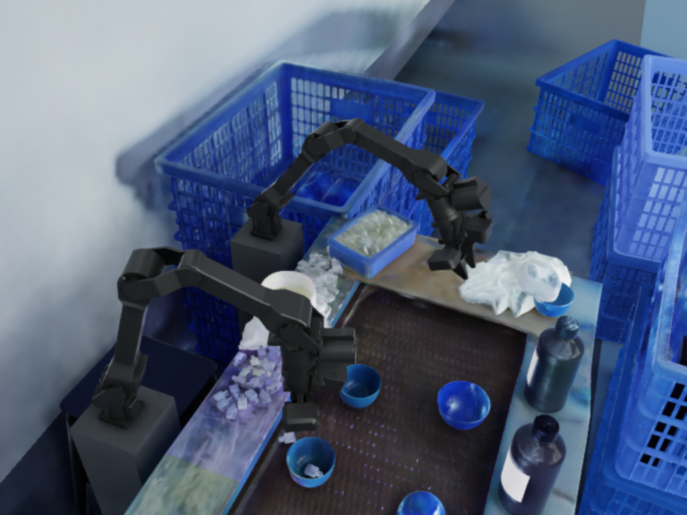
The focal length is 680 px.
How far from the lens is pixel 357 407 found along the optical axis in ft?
4.374

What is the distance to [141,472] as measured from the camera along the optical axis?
4.209 feet

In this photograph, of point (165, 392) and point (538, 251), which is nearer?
point (165, 392)

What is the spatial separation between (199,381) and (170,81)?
2.888 feet

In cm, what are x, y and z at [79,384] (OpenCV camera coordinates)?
(-69.3, 33.4, 177.1)

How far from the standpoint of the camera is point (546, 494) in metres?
1.103

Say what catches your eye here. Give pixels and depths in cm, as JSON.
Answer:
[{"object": "blue bowl", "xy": [472, 408], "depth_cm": 134.3}, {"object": "dark bottle", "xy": [535, 485], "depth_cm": 107.9}, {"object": "large blue crate", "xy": [167, 160], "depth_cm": 199.9}]

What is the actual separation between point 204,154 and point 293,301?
1.216 metres

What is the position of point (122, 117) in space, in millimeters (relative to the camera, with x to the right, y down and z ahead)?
(-597, -378, 1821)

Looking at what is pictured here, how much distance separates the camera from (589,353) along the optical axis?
1446 millimetres

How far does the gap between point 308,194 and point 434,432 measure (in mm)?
1036

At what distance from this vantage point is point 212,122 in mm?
2175

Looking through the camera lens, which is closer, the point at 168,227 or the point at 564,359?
the point at 564,359

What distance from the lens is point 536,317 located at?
1510 mm

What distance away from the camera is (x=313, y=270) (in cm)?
160.0

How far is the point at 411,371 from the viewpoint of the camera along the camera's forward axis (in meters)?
1.434

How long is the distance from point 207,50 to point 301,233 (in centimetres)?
75.8
